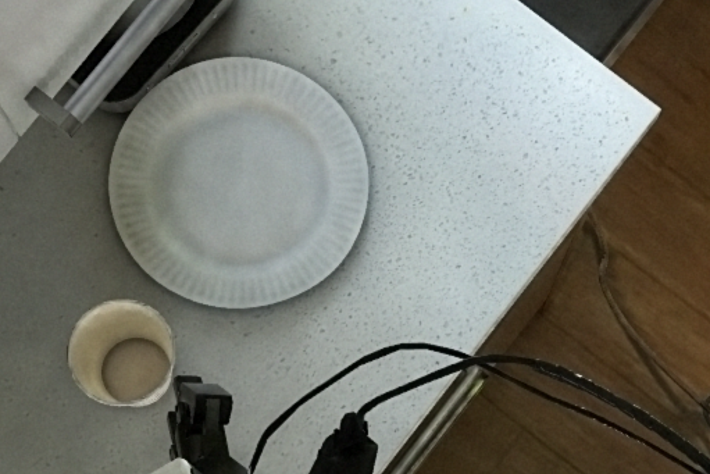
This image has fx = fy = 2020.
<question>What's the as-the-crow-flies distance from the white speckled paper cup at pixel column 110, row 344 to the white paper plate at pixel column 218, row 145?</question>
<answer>20 cm.</answer>
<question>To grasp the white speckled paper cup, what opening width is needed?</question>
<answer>9 cm.</answer>
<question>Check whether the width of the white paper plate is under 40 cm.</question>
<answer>Yes.</answer>
